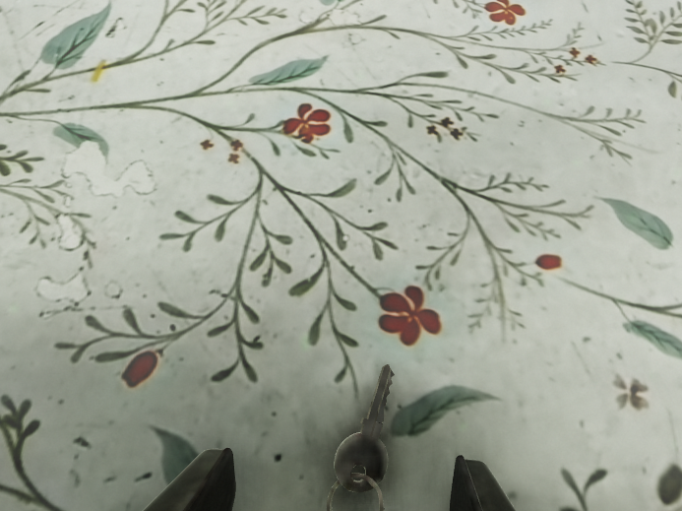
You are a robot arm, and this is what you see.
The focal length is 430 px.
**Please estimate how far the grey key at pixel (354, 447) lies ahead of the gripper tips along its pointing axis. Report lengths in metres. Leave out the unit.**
0.018

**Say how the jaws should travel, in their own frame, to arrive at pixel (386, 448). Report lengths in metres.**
right 0.009, down 0.014 and forward 0.022

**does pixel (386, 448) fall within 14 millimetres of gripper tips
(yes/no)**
No.

